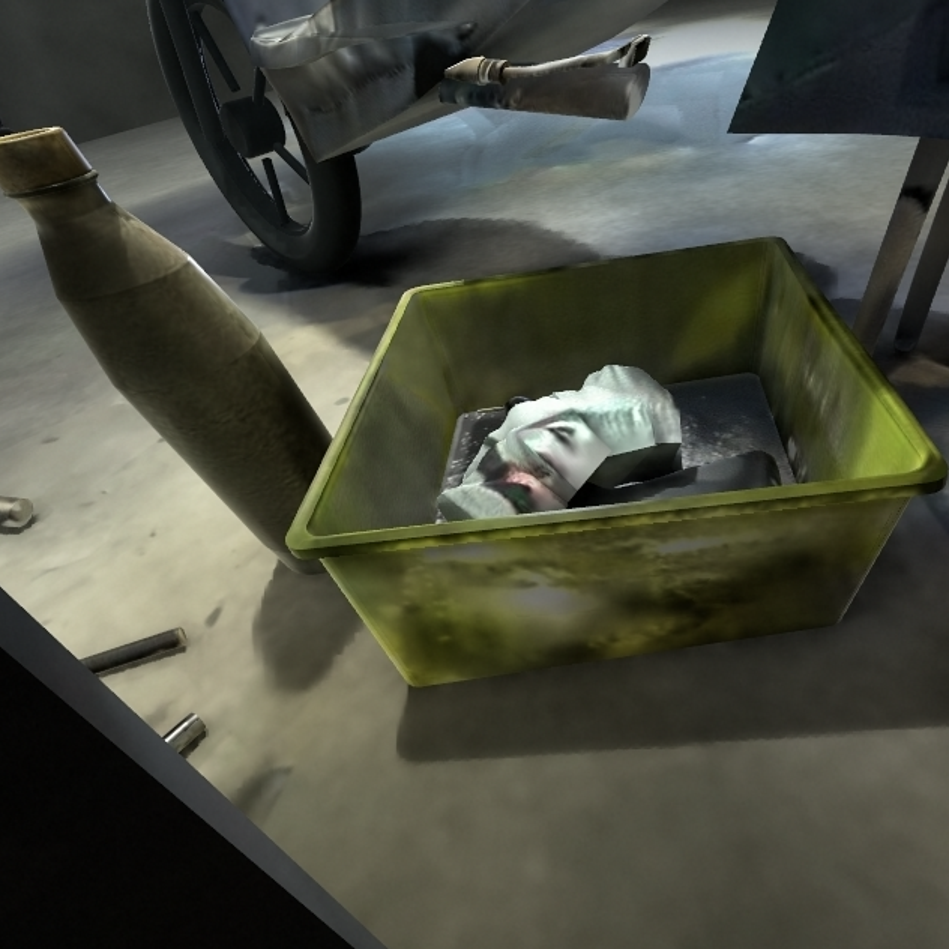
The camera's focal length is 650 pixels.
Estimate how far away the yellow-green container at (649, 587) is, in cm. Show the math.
Actual size: about 36.8 cm
Edges: (301, 504), (912, 414)
Apparent size = sqrt((912 - 301)^2 + (504 - 414)^2) = 618 px
Depth = focal length * actual size / apparent size = 650 * 36.8 / 618 = 38.7 cm
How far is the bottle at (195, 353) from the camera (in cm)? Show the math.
Actual size: about 9.6 cm
Edges: (136, 409), (241, 310)
Apparent size = sqrt((241 - 136)^2 + (409 - 310)^2) = 144 px
Depth = focal length * actual size / apparent size = 650 * 9.6 / 144 = 43.3 cm
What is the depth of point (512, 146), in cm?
176.2
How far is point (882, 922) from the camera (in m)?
0.319
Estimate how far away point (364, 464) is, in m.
0.467
